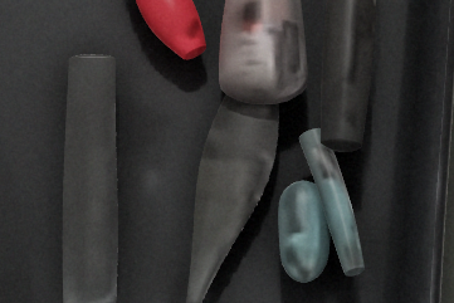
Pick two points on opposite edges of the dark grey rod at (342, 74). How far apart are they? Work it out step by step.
True size ≈ 1.4 cm
Edge pixels: (322, 73), (370, 76)
Apparent size = √((370 − 322)² + (76 − 73)²) = 48 px
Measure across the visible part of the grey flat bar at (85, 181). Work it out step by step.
True size ≈ 1.5 cm
Edge pixels: (63, 181), (116, 181)
Apparent size = 116 − 63 = 53 px
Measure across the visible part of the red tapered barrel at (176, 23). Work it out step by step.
True size ≈ 1.4 cm
Edge pixels: (154, 33), (198, 14)
Apparent size = √((198 − 154)² + (33 − 14)²) = 48 px
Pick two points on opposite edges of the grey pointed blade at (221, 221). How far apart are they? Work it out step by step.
True size ≈ 5.9 cm
Edge pixels: (202, 302), (251, 104)
Apparent size = √((251 − 202)² + (302 − 104)²) = 204 px
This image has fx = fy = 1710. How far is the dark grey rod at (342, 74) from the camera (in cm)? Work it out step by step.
Depth = focal length × true size / apparent size = 1710 × 1.4 / 48 = 49.9 cm
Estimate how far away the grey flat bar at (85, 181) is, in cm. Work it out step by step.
Depth = focal length × true size / apparent size = 1710 × 1.5 / 53 = 48.4 cm
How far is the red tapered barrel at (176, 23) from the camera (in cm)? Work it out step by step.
Depth = focal length × true size / apparent size = 1710 × 1.4 / 48 = 49.9 cm
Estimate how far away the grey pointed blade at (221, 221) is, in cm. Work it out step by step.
Depth = focal length × true size / apparent size = 1710 × 5.9 / 204 = 49.5 cm
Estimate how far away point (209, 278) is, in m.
0.47
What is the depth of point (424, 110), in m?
0.48
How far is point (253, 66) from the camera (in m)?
0.48
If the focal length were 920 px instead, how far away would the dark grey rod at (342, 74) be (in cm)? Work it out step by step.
Depth = focal length × true size / apparent size = 920 × 1.4 / 48 = 26.8 cm
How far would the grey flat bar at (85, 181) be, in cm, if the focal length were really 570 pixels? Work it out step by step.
Depth = focal length × true size / apparent size = 570 × 1.5 / 53 = 16.1 cm
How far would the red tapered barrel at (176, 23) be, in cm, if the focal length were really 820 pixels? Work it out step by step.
Depth = focal length × true size / apparent size = 820 × 1.4 / 48 = 23.9 cm
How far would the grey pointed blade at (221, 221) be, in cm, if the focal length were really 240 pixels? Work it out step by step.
Depth = focal length × true size / apparent size = 240 × 5.9 / 204 = 6.9 cm
